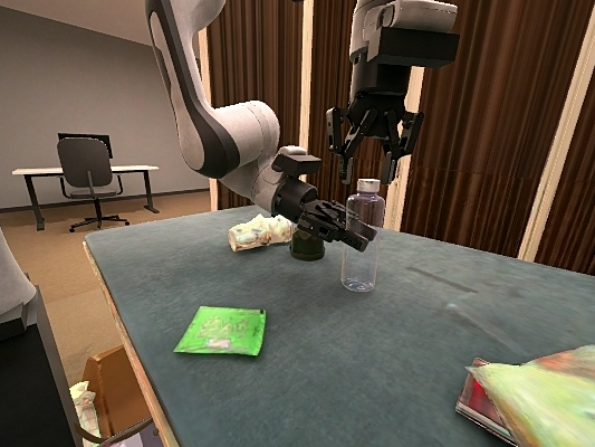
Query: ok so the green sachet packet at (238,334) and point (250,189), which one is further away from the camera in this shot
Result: point (250,189)
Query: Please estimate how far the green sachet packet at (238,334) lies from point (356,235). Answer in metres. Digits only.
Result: 0.217
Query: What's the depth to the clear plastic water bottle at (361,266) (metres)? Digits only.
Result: 0.389
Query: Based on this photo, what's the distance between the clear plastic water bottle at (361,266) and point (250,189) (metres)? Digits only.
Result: 0.232
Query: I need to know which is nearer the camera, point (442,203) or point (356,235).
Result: point (356,235)
